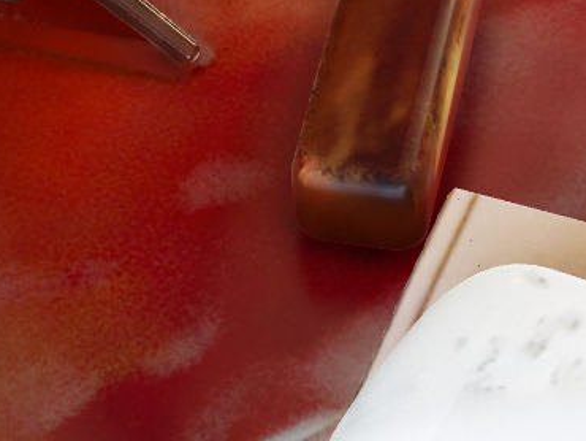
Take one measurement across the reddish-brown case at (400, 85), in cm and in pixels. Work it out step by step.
True size ≈ 5.0 cm
Edge pixels: (318, 65), (459, 100)
Size in pixels = sqrt((459 - 318)^2 + (100 - 65)^2) = 145 px
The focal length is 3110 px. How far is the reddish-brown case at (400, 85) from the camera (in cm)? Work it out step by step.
Distance = focal length * true size / size in pixels = 3110 * 5.0 / 145 = 107.2 cm
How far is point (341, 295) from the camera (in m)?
1.026
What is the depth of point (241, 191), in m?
1.060
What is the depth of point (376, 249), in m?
1.038
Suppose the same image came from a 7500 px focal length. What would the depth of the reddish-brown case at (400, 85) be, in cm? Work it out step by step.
Distance = focal length * true size / size in pixels = 7500 * 5.0 / 145 = 258.6 cm
